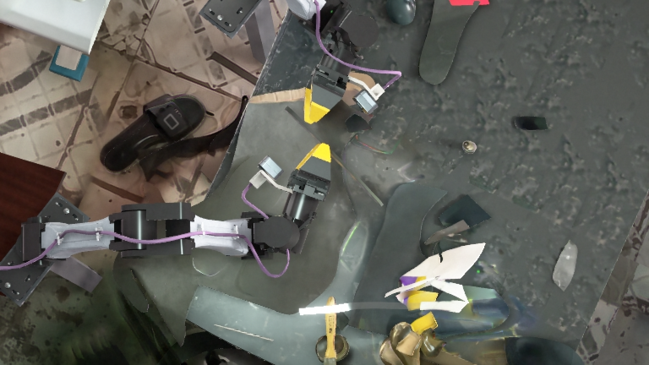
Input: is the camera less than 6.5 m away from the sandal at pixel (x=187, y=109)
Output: Yes
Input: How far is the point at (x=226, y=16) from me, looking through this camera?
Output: About 4.07 m
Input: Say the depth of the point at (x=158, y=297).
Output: About 4.03 m
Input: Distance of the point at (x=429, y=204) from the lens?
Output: About 4.00 m
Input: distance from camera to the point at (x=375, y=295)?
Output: About 4.02 m
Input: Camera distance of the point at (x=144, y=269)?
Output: About 4.05 m
